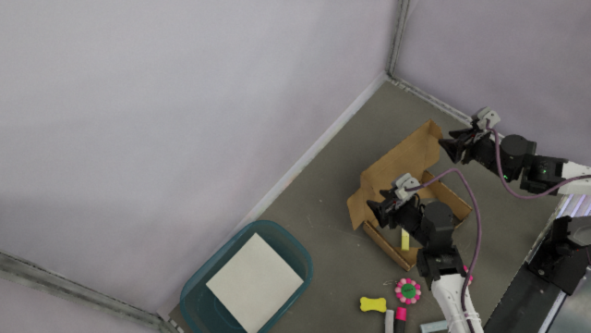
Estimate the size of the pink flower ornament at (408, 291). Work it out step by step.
Actual span ≈ 7.1 cm
Opposite edges: (408, 278), (408, 304)
Span in the image = 304 − 278 = 26 px
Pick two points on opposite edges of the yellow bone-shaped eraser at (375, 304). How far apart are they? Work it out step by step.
Actual span ≈ 7.1 cm
Opposite edges: (360, 304), (385, 305)
Span in the image = √((385 − 360)² + (305 − 304)²) = 25 px
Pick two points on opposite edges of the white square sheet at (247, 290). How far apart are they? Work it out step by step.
Actual span ≈ 21.0 cm
Opposite edges: (228, 310), (281, 257)
Span in the image = √((281 − 228)² + (310 − 257)²) = 75 px
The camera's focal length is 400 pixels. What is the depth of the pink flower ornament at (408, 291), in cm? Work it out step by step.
Depth = focal length × actual span / span in the image = 400 × 7.1 / 26 = 109.2 cm
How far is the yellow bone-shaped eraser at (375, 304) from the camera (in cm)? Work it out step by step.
Depth = focal length × actual span / span in the image = 400 × 7.1 / 25 = 113.6 cm
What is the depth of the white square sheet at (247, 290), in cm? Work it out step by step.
Depth = focal length × actual span / span in the image = 400 × 21.0 / 75 = 112.0 cm
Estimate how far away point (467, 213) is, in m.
1.218
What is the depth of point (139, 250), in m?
0.941
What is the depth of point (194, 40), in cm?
69.9
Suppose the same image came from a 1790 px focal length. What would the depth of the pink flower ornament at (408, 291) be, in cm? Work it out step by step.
Depth = focal length × actual span / span in the image = 1790 × 7.1 / 26 = 488.8 cm
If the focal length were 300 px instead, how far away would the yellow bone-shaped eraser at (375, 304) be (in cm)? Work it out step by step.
Depth = focal length × actual span / span in the image = 300 × 7.1 / 25 = 85.2 cm
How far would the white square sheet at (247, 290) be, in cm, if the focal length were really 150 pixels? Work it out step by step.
Depth = focal length × actual span / span in the image = 150 × 21.0 / 75 = 42.0 cm
